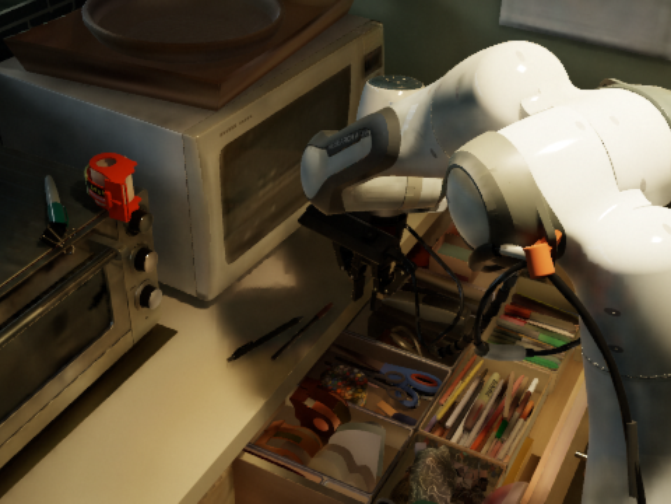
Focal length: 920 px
From the viewpoint, the surface at (248, 235) is farther than the surface at (127, 182) by approximately 0.24 meters.
From the viewpoint, the black pen seen at (267, 336) is farther than the surface at (18, 426) by approximately 0.23 meters.
From the viewpoint, the surface at (192, 28) is farther than the surface at (147, 165) by approximately 0.20 meters.
From the viewpoint, the surface at (18, 324) is farther than the surface at (596, 378) by approximately 0.30 meters.
Between the surface at (147, 165) and the black pen seen at (267, 336), the distance is 0.30 meters.
